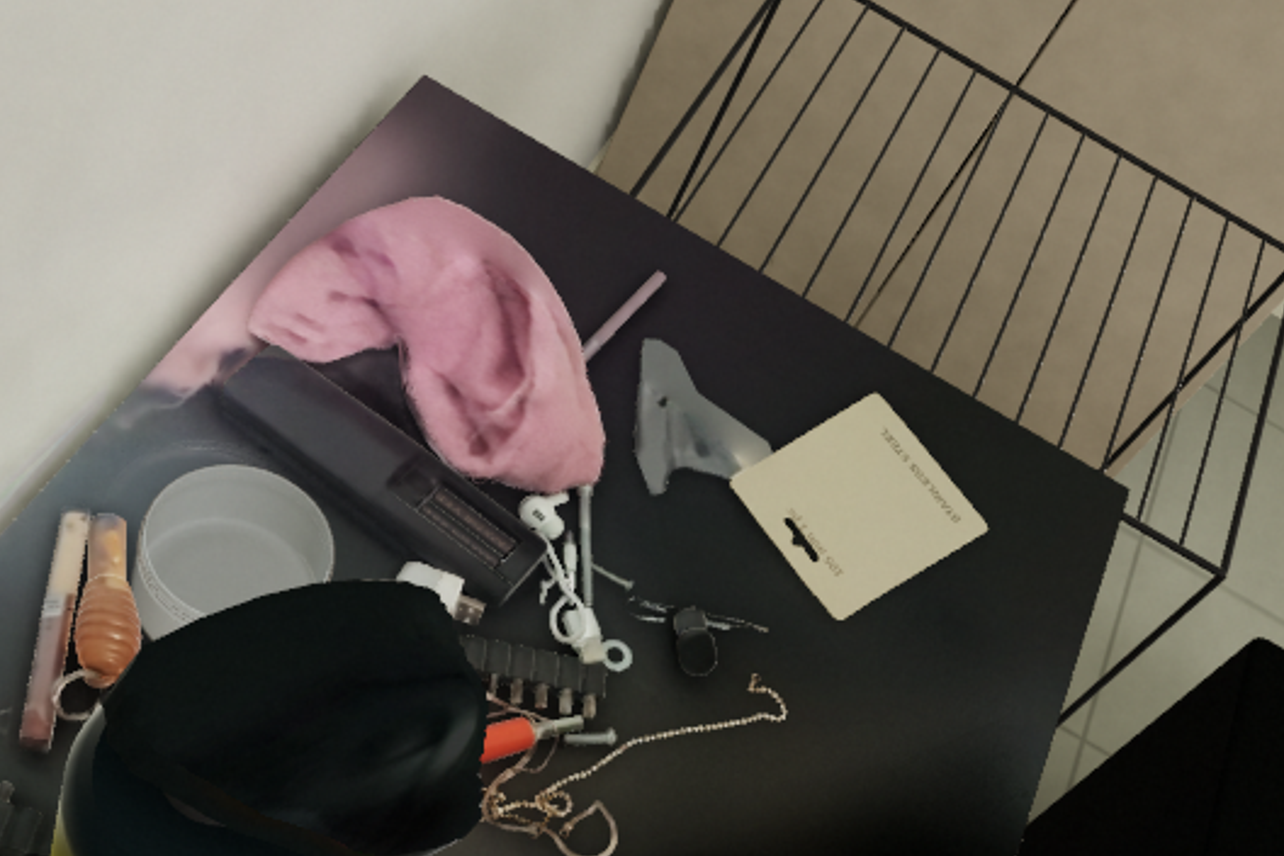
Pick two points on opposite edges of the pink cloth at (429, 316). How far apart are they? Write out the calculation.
Actual size ≈ 17.8 cm
Endpoints: (316, 239), (607, 438)
Size in the image = √((607 - 316)² + (438 - 239)²) = 353 px
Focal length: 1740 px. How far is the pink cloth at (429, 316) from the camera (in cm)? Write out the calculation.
Depth = focal length · actual size / size in the image = 1740 · 17.8 / 353 = 87.7 cm
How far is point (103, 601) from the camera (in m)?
0.71
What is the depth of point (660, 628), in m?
0.83
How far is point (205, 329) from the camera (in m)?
0.84
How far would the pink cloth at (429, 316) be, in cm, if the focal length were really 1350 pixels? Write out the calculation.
Depth = focal length · actual size / size in the image = 1350 · 17.8 / 353 = 68.1 cm
